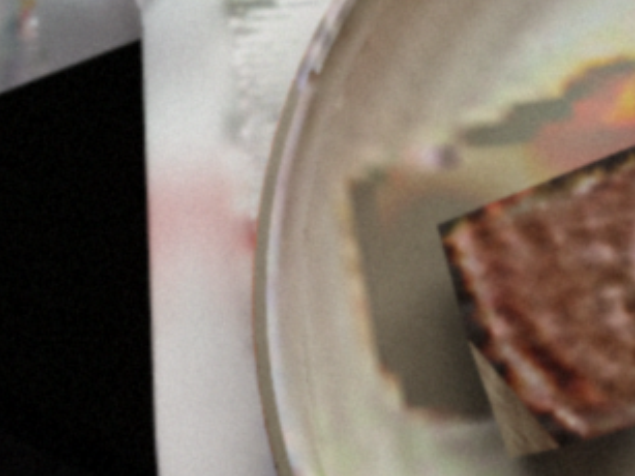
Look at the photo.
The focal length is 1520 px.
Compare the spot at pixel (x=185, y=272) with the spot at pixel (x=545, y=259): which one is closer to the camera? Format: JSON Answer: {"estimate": "spot at pixel (x=545, y=259)"}
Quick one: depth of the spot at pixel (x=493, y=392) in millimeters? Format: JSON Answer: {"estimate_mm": 224}
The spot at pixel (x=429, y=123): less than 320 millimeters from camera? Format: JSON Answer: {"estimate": true}
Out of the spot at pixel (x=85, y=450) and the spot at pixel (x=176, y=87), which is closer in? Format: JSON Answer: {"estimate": "spot at pixel (x=176, y=87)"}
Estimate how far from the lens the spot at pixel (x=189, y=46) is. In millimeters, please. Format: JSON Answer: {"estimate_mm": 273}
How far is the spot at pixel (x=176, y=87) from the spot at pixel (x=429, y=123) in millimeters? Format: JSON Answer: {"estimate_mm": 48}
